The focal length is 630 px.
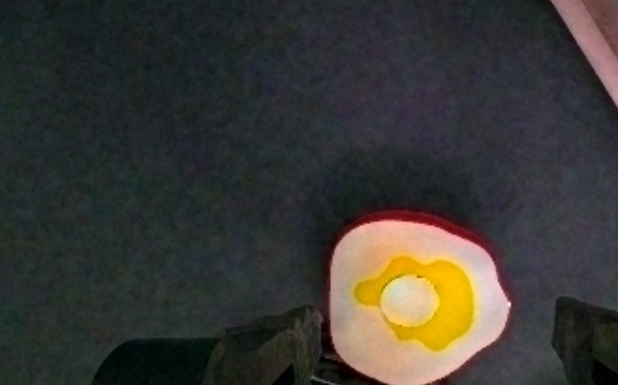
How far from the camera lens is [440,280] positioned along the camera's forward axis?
0.577ft

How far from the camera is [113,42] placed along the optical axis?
0.615ft

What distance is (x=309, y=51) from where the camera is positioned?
182mm

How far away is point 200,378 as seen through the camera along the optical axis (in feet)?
0.343

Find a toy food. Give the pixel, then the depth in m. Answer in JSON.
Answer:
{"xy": [414, 277], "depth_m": 0.176}

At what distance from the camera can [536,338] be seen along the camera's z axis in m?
0.209

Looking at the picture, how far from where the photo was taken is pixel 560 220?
19.3cm

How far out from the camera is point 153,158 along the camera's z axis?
0.654 ft

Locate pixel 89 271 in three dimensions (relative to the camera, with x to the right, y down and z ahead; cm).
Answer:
(-6.8, 2.5, 21.6)

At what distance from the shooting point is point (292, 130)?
19.1cm

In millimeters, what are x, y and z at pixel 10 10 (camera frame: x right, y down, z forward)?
(-81, -51, 187)
